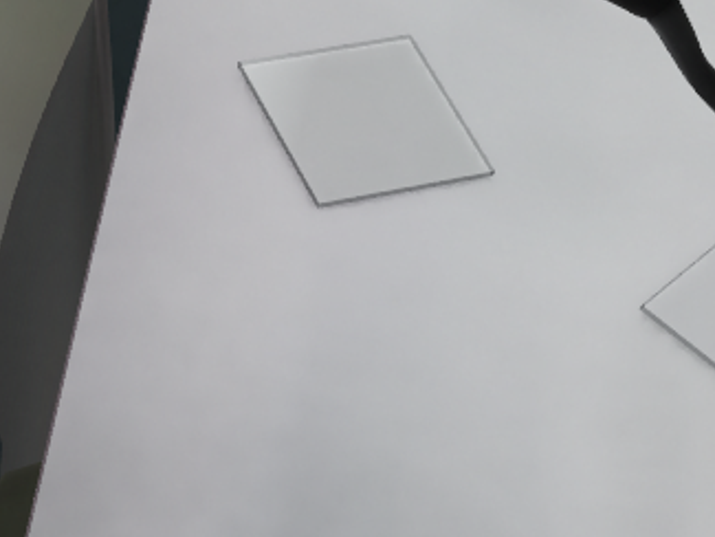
What's the camera depth reading for the spot at pixel (31, 436)? Round it.
Answer:
38 inches
Estimate the true distance between the small clear panel @ (405, 126) and the spot at pixel (20, 221). Round it.
Answer:
16 inches
Work out how far the spot at pixel (71, 271) is from the camera's viewpoint. Round it.
Answer:
37 inches
How far off is the small clear panel @ (405, 126) from whoever took this picture? Round it.
Answer:
28 inches
I want to know how far the spot at pixel (71, 271) is from the spot at pixel (82, 78). Round it.
Answer:
4 inches
